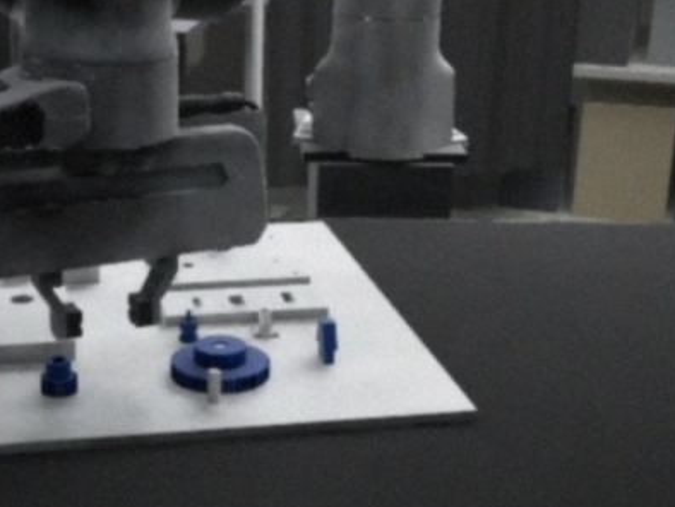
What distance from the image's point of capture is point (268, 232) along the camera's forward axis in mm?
1108

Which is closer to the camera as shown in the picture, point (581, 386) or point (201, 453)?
point (201, 453)

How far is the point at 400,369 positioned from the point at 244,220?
144 mm

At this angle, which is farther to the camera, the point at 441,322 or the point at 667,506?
the point at 441,322

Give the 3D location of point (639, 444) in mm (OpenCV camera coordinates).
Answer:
(175, 111, 771)

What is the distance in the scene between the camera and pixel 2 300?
89.5 cm

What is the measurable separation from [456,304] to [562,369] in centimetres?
13.0

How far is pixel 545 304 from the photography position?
0.987 m

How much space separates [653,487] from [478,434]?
0.105 m

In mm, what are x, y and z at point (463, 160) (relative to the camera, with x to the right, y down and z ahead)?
(130, -96, 1380)

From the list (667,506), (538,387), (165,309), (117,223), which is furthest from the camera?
(165,309)

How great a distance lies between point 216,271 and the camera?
98.6cm

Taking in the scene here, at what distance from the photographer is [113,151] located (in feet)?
2.370

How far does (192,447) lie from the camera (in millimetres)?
742

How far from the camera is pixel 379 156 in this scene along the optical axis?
136.1cm

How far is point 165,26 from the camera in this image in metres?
0.718

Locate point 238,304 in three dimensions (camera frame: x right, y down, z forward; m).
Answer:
(-0.071, 0.036, 0.941)

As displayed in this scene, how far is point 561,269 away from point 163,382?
388mm

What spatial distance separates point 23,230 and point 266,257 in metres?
0.320

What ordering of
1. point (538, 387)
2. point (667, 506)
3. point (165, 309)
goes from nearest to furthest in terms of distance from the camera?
point (667, 506) → point (538, 387) → point (165, 309)

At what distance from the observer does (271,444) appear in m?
0.750

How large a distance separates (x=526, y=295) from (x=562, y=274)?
0.201ft
